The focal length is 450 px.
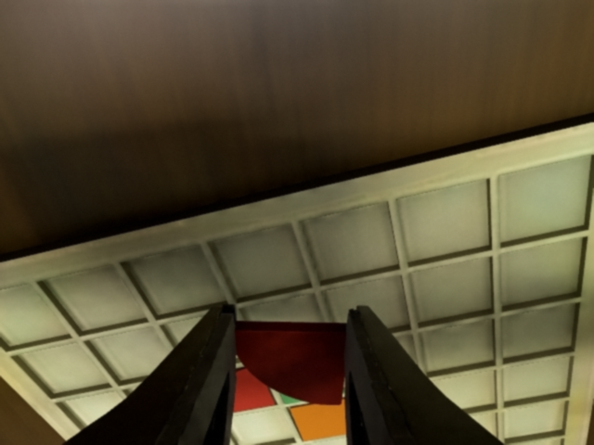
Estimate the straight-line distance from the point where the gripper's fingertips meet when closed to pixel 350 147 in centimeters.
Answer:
5.4

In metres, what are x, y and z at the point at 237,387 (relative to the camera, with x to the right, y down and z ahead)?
(-0.023, 0.064, 0.174)

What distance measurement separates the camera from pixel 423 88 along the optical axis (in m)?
0.117

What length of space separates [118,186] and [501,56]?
0.362 ft

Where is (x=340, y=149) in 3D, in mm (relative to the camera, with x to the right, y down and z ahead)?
(12, -21, 126)

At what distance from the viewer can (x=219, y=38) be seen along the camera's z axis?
0.358ft

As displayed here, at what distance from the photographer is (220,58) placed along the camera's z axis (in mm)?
112

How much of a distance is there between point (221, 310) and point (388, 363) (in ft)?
0.129

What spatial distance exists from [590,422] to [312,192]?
0.596 ft

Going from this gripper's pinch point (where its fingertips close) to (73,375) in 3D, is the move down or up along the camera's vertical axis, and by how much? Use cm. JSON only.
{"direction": "down", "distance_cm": 3.5}

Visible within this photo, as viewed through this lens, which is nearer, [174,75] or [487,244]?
[174,75]

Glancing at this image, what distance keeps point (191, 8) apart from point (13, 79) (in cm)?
5.0

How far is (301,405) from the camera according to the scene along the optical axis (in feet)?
0.597

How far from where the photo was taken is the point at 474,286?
5.98 inches

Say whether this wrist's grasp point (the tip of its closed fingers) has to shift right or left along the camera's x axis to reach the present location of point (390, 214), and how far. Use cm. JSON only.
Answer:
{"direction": "right", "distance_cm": 2.9}

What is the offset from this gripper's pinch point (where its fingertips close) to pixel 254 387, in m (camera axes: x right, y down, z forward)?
(-0.015, 0.041, 0.073)

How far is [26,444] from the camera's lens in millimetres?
203

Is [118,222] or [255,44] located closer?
[255,44]

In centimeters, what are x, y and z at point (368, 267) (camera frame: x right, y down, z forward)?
(2.4, 1.5, 14.6)

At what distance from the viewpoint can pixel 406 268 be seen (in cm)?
14.3

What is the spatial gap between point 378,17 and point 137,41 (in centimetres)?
5.9

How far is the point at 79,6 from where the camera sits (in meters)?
0.104

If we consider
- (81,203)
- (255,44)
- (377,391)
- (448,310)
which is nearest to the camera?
(377,391)

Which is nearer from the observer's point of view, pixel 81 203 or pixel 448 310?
pixel 81 203

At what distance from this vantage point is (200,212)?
0.131 meters

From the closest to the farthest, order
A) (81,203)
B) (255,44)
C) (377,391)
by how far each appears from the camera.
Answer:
(377,391) → (255,44) → (81,203)
